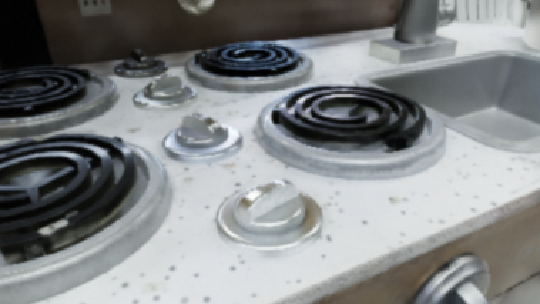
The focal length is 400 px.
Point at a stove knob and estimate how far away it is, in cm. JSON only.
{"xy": [275, 196], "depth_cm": 19.1}
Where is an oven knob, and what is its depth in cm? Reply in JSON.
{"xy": [460, 301], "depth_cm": 20.9}
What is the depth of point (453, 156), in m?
0.262
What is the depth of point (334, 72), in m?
0.417
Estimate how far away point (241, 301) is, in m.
0.158
